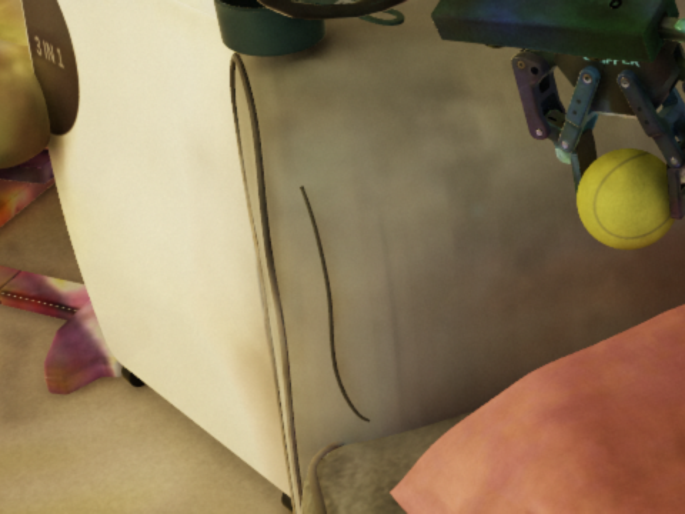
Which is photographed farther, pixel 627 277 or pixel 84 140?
pixel 84 140

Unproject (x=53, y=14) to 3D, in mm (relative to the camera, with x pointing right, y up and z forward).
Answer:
(-322, 269, 1559)

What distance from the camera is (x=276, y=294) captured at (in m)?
1.073

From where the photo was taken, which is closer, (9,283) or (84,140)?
(84,140)

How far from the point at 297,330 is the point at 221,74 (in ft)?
1.115

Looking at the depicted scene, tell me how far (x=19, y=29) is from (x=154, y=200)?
1.634 feet

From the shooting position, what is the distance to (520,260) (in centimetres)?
106.2

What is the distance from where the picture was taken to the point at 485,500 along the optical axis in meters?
0.905

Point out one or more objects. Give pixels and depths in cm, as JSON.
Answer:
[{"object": "tennis ball", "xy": [611, 202], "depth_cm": 86.0}]

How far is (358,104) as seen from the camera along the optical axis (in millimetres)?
1072

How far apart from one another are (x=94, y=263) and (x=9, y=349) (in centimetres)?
31.8

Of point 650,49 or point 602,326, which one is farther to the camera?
point 602,326

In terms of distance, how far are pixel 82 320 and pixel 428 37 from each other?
1004 mm

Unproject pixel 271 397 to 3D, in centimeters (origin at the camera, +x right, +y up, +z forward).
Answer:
(-7.6, -15.1, 149.7)

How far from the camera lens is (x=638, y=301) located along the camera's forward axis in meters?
1.108

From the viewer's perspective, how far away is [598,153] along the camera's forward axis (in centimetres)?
105.4

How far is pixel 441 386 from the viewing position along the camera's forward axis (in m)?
1.092

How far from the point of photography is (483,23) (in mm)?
757
